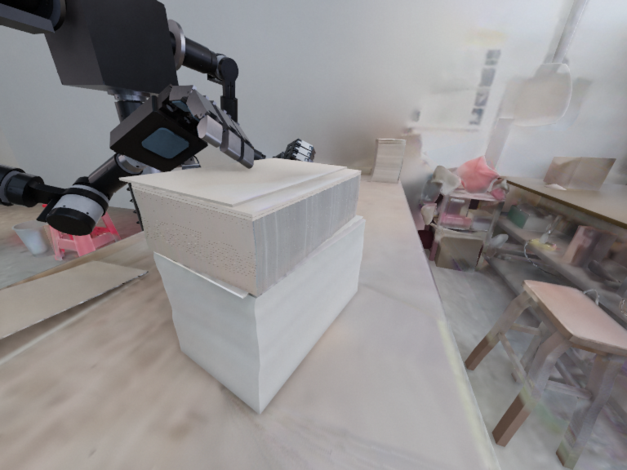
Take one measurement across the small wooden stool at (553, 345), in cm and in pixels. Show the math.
True span ≈ 69.6 cm
Opposite edges: (503, 447), (580, 290)
Apparent span = √((580 − 503)² + (447 − 290)²) = 175 px
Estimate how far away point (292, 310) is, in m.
0.306
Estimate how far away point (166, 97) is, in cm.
35.6
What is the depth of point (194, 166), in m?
0.481
